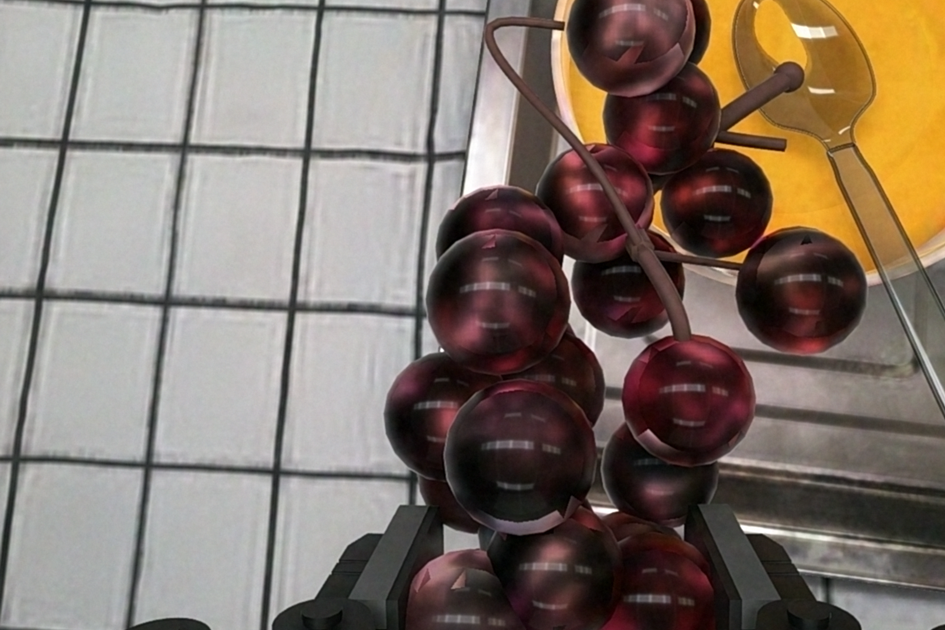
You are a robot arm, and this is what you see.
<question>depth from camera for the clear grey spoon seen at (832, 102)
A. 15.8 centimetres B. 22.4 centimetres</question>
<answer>B</answer>
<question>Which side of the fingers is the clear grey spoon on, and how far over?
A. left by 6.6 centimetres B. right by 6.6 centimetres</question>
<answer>B</answer>
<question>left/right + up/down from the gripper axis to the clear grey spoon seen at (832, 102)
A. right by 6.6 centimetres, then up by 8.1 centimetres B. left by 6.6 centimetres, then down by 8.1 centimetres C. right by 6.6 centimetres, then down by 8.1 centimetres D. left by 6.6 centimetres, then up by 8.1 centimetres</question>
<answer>A</answer>
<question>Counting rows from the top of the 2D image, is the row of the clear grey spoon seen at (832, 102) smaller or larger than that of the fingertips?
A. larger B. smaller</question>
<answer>B</answer>
